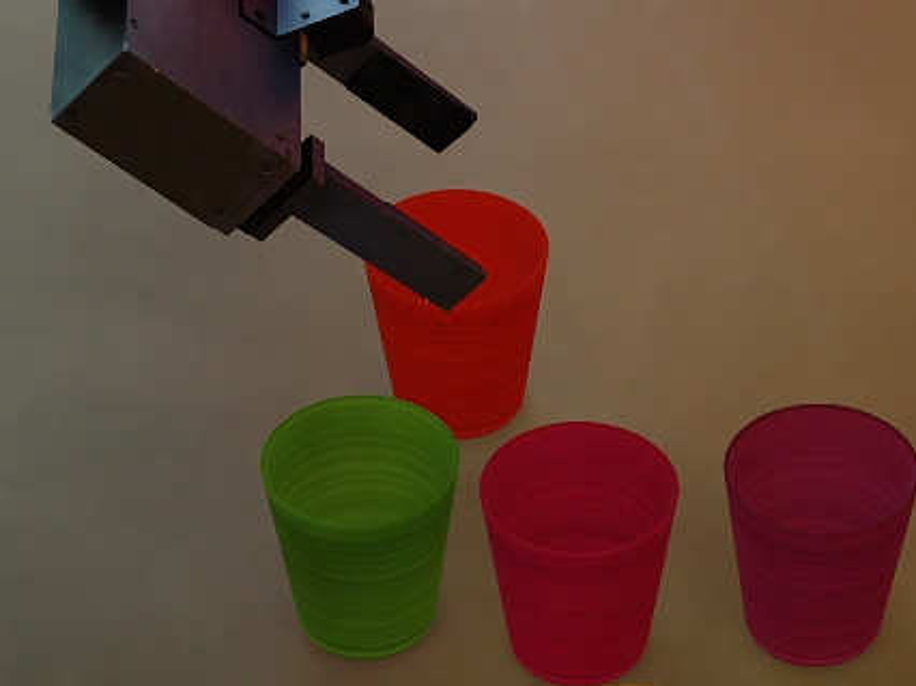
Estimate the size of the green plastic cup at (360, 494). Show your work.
Actual size ~ 10.3 cm
Edge pixels: (360, 395), (360, 660)
Apparent size = 660 - 395 = 265 px
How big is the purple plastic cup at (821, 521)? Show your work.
Actual size ~ 10.2 cm
Edge pixels: (821, 404), (821, 666)
Apparent size = 666 - 404 = 262 px
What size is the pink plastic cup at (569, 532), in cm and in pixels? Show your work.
Actual size ~ 10.1 cm
Edge pixels: (539, 677), (593, 421)
Apparent size = sqrt((593 - 539)**2 + (677 - 421)**2) = 262 px
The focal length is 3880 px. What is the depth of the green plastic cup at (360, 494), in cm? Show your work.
Depth = focal length * actual size / apparent size = 3880 * 10.3 / 265 = 150.8 cm
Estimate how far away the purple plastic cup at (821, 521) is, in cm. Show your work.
Depth = focal length * actual size / apparent size = 3880 * 10.2 / 262 = 151.1 cm
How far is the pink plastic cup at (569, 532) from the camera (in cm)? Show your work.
Depth = focal length * actual size / apparent size = 3880 * 10.1 / 262 = 149.6 cm
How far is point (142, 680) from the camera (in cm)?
150.1
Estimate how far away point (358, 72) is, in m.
1.574
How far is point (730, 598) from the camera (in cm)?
154.9
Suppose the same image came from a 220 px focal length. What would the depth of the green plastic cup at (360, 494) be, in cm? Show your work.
Depth = focal length * actual size / apparent size = 220 * 10.3 / 265 = 8.6 cm
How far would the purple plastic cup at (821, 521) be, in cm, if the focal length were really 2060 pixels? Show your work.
Depth = focal length * actual size / apparent size = 2060 * 10.2 / 262 = 80.2 cm
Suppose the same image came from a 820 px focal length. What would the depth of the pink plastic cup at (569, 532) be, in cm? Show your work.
Depth = focal length * actual size / apparent size = 820 * 10.1 / 262 = 31.6 cm
